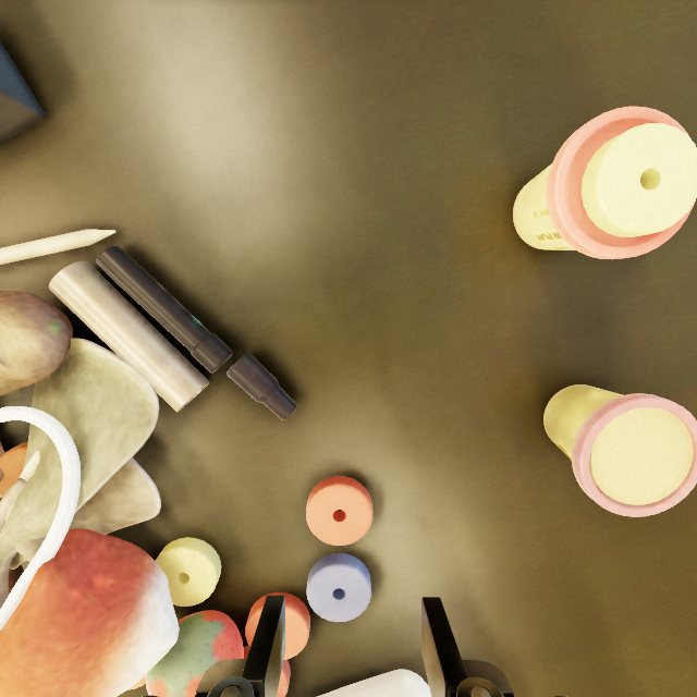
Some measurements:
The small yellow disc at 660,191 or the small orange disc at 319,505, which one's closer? small yellow disc
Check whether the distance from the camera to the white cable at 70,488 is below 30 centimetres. yep
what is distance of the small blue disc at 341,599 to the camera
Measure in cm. 23.4
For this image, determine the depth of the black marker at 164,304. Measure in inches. 8.0
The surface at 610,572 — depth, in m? 0.245
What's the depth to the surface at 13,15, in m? 0.196
